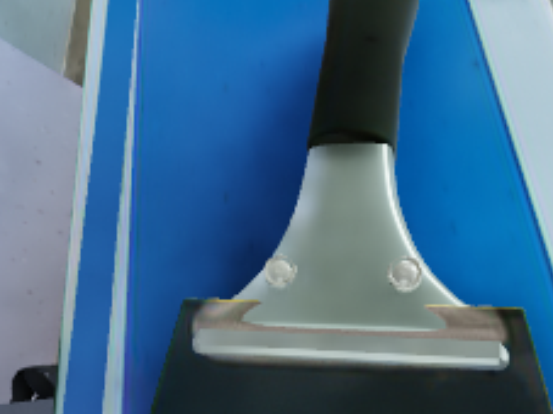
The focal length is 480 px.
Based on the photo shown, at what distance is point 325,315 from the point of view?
132 millimetres

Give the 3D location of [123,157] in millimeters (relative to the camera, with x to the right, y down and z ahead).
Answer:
(-60, -17, 219)

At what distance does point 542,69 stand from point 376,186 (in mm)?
90

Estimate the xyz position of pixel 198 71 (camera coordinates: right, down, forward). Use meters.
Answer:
(-0.030, -0.054, 0.231)

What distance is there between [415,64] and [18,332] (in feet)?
3.494

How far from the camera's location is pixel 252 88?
0.216 meters

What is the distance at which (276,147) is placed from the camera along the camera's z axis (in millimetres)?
196

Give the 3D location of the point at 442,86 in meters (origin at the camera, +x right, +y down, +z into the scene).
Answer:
(0.064, -0.042, 0.187)

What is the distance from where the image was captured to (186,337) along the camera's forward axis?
14.6 cm

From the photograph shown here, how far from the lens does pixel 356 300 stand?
0.427 feet

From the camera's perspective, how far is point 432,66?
19.3 cm

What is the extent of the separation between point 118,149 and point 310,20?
9.8 cm

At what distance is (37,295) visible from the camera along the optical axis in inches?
43.15

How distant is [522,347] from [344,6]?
12.2cm

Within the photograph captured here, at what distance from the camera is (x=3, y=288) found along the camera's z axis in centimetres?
105.3

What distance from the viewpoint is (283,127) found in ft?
0.657
